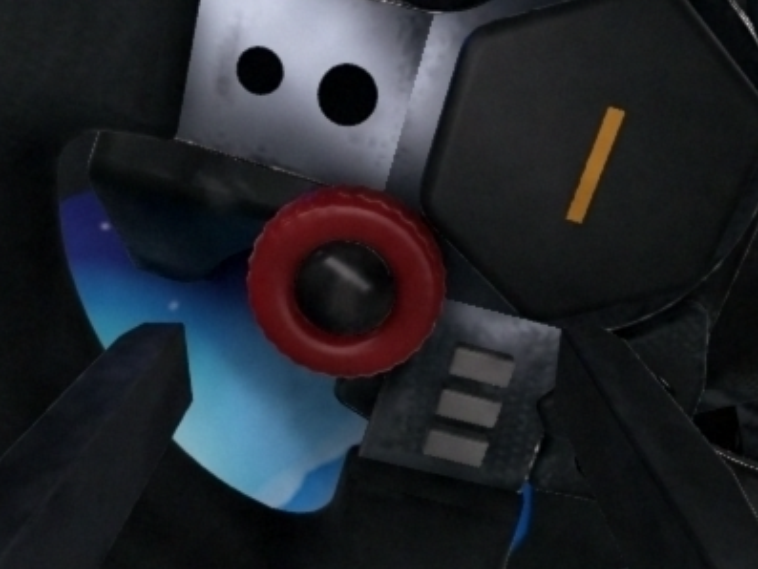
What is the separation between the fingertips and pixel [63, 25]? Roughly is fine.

Approx. 0.08 metres.

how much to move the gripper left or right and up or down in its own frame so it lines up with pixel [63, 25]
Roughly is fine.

0.05 metres left and 0.06 metres up.

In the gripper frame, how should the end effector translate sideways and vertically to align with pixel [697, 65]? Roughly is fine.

0.06 metres right and 0.05 metres up.

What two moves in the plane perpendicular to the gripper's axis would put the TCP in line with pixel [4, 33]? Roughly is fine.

0.06 metres left and 0.06 metres up.

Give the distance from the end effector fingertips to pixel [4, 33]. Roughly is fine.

Approx. 0.08 metres.

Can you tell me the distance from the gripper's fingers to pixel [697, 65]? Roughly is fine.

Approx. 0.08 metres.

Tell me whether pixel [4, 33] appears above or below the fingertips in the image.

Above.

